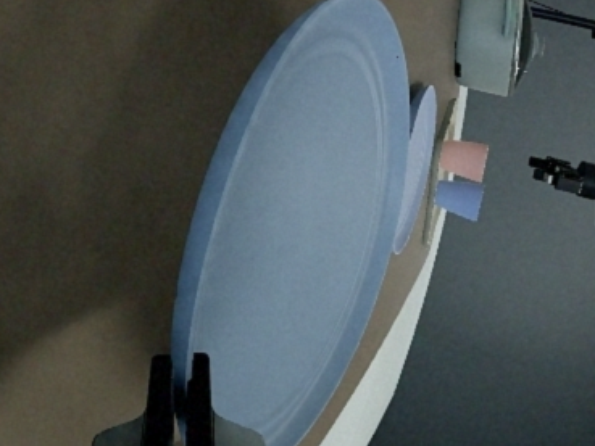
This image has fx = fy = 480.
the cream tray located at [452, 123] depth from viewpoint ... 1040 mm
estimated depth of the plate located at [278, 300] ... 198 mm
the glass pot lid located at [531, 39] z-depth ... 869 mm
